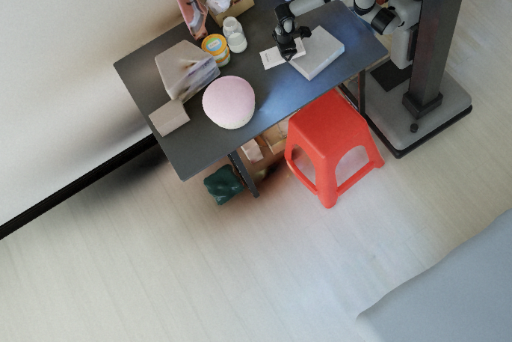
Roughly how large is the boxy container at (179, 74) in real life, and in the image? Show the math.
Physical size ≈ 22.5 cm
Edge pixels: (163, 83), (212, 55)
Size in pixels = √((212 - 163)² + (83 - 55)²) = 56 px
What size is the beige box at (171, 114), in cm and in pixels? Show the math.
Physical size ≈ 14.0 cm
Edge pixels: (154, 126), (184, 107)
Size in pixels = √((184 - 154)² + (126 - 107)²) = 36 px
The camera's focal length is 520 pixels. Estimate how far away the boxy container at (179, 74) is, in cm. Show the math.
Distance = focal length × physical size / size in pixels = 520 × 22.5 / 56 = 208.9 cm
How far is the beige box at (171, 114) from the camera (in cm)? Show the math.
Distance = focal length × physical size / size in pixels = 520 × 14.0 / 36 = 202.2 cm
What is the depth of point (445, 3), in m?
1.84
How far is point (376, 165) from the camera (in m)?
2.65
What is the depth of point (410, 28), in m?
2.15
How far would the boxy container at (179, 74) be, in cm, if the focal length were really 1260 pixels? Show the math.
Distance = focal length × physical size / size in pixels = 1260 × 22.5 / 56 = 506.2 cm
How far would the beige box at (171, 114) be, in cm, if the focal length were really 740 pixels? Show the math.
Distance = focal length × physical size / size in pixels = 740 × 14.0 / 36 = 287.8 cm
